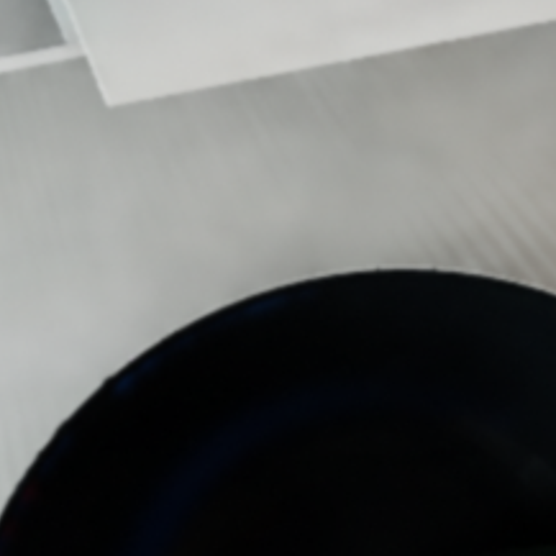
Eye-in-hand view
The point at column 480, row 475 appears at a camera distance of 0.289 meters.
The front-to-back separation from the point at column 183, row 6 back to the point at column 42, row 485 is 0.048 meters.
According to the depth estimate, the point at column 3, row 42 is 0.225 meters from the camera.
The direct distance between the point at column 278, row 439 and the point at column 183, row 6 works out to 0.126 meters.
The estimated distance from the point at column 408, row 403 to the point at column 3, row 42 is 0.122 meters.
